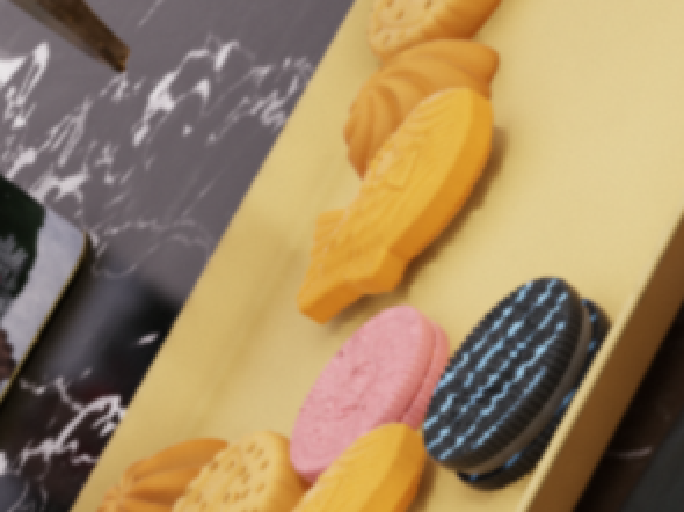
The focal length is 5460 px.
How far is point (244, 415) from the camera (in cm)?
127.2
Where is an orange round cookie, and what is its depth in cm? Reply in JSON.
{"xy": [420, 3], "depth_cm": 130.1}
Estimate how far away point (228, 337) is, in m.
1.301
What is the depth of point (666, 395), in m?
1.103
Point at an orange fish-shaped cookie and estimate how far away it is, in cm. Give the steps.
Pixel: (444, 147)
Edge pixels: (301, 314), (489, 101)
Apparent size = √((489 - 301)² + (314 - 101)²) = 284 px
Actual size ≈ 6.6 cm
Distance from the camera = focal length · actual size / apparent size = 5460 · 6.6 / 284 = 126.9 cm
